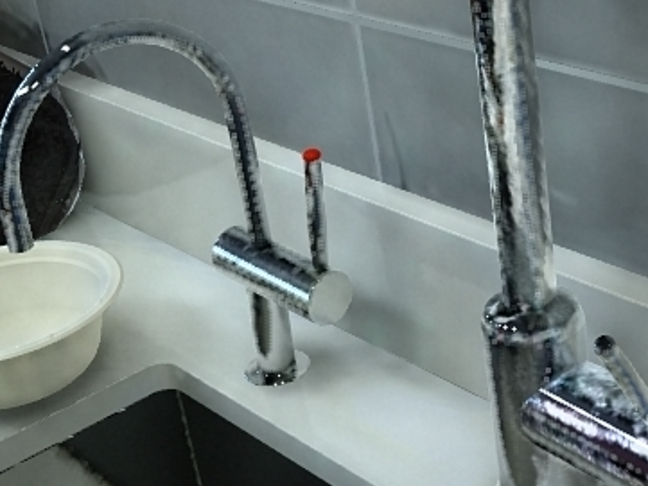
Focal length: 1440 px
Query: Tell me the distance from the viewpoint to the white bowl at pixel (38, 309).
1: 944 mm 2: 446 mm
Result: 1
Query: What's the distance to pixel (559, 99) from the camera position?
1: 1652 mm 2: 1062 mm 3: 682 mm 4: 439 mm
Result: 3
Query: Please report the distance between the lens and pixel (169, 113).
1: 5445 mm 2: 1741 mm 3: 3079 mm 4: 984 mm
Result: 4
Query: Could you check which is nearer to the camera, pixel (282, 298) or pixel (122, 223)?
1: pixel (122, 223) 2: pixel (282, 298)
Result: 2
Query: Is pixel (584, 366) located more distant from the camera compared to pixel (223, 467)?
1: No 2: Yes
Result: 1
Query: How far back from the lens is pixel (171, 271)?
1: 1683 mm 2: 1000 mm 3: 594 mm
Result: 2
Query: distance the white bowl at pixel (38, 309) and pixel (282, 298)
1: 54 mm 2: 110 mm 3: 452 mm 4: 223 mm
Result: 4
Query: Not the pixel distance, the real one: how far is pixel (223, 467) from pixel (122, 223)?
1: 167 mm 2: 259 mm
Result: 2
